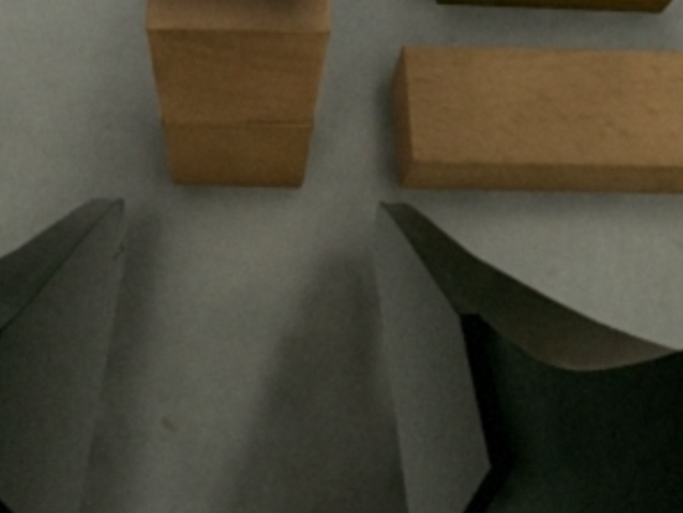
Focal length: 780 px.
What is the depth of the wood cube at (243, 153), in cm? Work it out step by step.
Physical span ≈ 3.0 cm
Endpoints: (166, 152), (308, 154)
Apparent span = √((308 - 166)² + (154 - 152)²) = 142 px
Distance from the camera = focal length × physical span / apparent span = 780 × 3.0 / 142 = 16.5 cm
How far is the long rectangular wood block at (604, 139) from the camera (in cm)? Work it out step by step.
Physical span ≈ 3.2 cm
Endpoints: (604, 191), (606, 51)
Apparent span = √((606 - 604)² + (191 - 51)²) = 140 px
Distance from the camera = focal length × physical span / apparent span = 780 × 3.2 / 140 = 17.8 cm
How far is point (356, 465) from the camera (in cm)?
15.5
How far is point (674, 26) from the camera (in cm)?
20.2
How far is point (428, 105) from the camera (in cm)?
17.1
